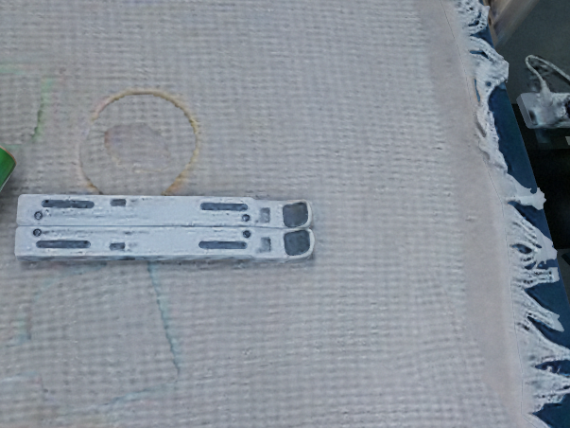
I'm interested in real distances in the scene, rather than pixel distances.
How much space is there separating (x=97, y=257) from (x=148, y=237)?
5.0 cm

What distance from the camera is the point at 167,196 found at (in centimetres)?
74.6

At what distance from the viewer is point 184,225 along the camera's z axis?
0.739 meters

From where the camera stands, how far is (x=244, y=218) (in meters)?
0.752

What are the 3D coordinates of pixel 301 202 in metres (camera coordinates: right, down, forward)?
(0.016, -0.012, 0.771)

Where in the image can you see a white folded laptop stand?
(92, 233)

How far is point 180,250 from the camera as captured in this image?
0.727 metres

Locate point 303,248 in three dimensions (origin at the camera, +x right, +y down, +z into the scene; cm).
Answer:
(1.9, 3.4, 75.1)

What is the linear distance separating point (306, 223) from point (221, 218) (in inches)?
3.38

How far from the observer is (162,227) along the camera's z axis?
73.2 centimetres

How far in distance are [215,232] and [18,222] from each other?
0.597 ft

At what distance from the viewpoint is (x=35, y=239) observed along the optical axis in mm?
704

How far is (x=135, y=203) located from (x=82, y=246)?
6.5 centimetres

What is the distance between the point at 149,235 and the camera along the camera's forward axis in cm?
72.7

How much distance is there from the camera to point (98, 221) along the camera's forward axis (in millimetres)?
722
